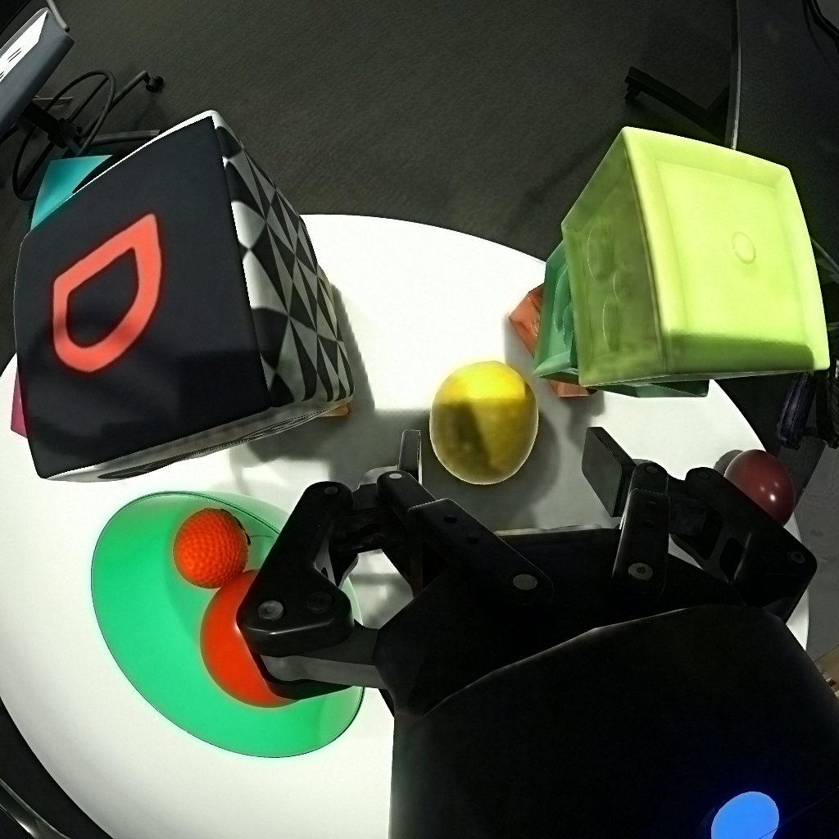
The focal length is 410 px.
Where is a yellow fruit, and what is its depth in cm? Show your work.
Location: (464, 422)
Edges: (483, 361), (483, 484)
Span in pixels = 484 - 361 = 123 px
Physical span ≈ 5.7 cm
Depth = focal length × physical span / span in pixels = 410 × 5.7 / 123 = 19.0 cm
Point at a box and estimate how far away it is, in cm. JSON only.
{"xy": [208, 325], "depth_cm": 7.2}
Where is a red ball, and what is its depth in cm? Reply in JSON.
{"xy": [209, 562], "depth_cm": 18.3}
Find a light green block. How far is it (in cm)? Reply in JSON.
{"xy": [668, 208], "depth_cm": 6.6}
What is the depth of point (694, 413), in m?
0.222
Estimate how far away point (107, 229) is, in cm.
7.1
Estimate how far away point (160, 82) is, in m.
0.932
